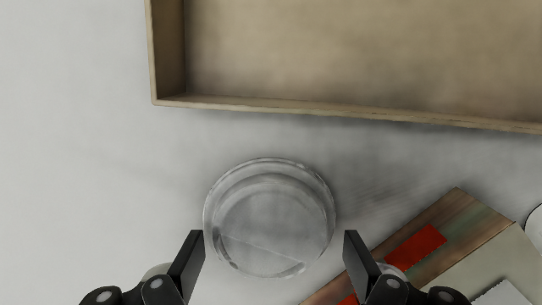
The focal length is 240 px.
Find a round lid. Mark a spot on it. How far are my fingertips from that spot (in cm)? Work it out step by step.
Where the fingertips would meet: pixel (273, 229), depth ≈ 15.8 cm
Round lid: pixel (269, 225), depth ≈ 14.7 cm
Ahead = object depth − fingertip depth = 14.7 − 15.8 = -1.1 cm
Right of the fingertips ≈ -0.2 cm
Down from the fingertips ≈ -0.6 cm
Distance = √(ahead² + right² + down²) = √((-1.1)² + (-0.2)² + (-0.6)²) = 1.3 cm
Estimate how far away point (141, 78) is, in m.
0.14
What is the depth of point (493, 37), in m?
0.13
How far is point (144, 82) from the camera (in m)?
0.14
